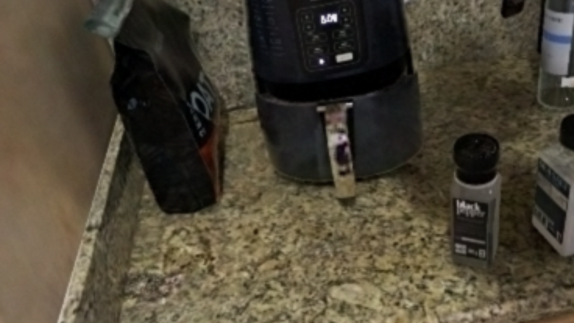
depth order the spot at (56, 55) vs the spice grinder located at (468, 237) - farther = spot at (56, 55)
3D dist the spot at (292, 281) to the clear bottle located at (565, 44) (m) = 0.568
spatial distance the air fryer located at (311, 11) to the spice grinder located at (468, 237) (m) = 0.368
